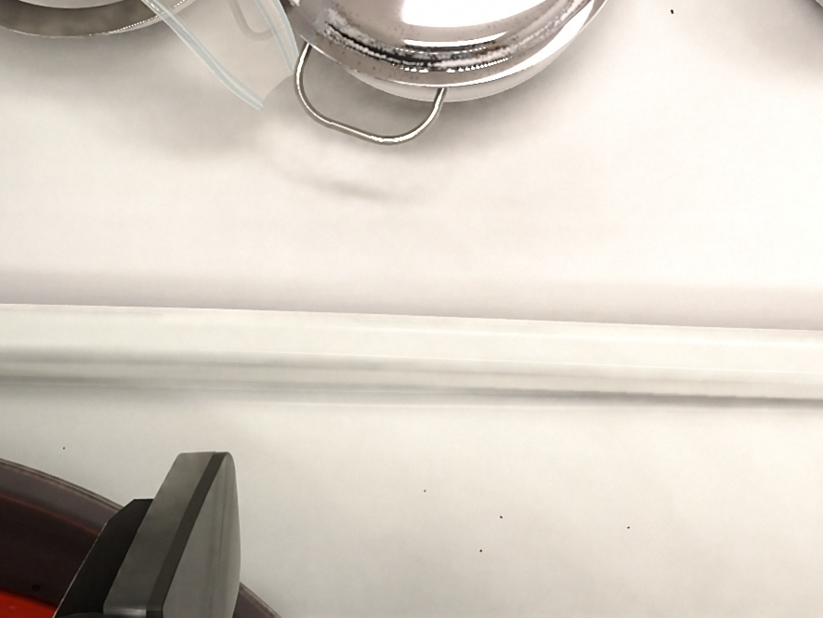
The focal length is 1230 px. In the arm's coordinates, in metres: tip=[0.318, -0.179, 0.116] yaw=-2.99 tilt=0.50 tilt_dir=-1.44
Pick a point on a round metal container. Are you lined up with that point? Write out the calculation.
Round metal container: pixel (435, 106)
Where the gripper would land: (515, 455)
Error right in the image ≈ -0.020 m
Error up in the image ≈ 0.083 m
Image right, in the arm's axes = (cos(yaw), sin(yaw)) = (cos(-2.99), sin(-2.99)) = (-0.989, -0.151)
Image up, in the arm's axes = (-sin(yaw), cos(yaw)) = (0.151, -0.989)
Move = error right × image right + error up × image up = -0.020 × (-0.989, -0.151) + 0.083 × (0.151, -0.989) = (0.032, -0.079) m
New position = tip + move = (0.318, -0.179) + (0.032, -0.079) = (0.350, -0.258) m
Length of the move = √(0.032² + (-0.079)²) = 0.085 m
Lined up (within 0.02 m)? 0.085 ≥ 0.02, so no
